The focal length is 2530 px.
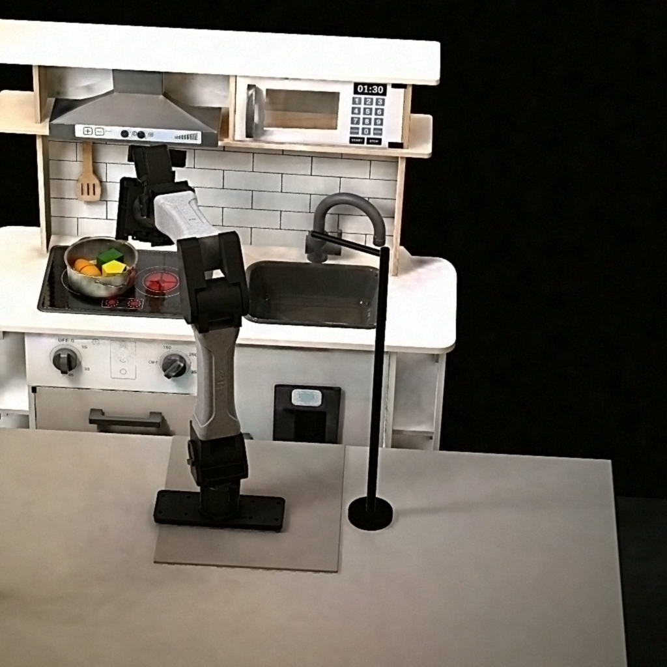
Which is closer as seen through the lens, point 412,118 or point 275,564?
point 275,564

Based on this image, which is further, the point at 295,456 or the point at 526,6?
the point at 526,6

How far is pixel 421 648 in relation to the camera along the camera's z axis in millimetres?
3698

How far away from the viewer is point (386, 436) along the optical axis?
4.22m

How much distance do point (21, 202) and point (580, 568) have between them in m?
1.80

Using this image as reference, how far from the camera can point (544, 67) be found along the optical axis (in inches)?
193.96

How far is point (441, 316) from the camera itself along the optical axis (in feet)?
13.70

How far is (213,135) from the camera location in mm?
4081

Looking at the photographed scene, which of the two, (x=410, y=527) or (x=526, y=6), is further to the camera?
(x=526, y=6)

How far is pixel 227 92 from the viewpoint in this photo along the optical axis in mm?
4167

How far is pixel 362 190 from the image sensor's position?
4.25 metres

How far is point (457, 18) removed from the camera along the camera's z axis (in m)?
4.93

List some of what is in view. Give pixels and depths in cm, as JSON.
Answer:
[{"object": "wooden slotted spatula", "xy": [88, 170], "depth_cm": 422.9}, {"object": "oven knob", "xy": [178, 367], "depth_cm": 412.9}, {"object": "tap spout", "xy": [350, 198], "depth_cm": 420.1}]

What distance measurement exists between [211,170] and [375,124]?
1.082 feet

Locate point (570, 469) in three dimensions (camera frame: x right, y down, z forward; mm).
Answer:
(381, 219, 4054)

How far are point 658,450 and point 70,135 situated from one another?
4.492 feet

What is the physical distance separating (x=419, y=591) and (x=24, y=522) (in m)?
0.62

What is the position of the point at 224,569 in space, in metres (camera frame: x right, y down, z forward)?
(-0.165, 0.357, 3.826)
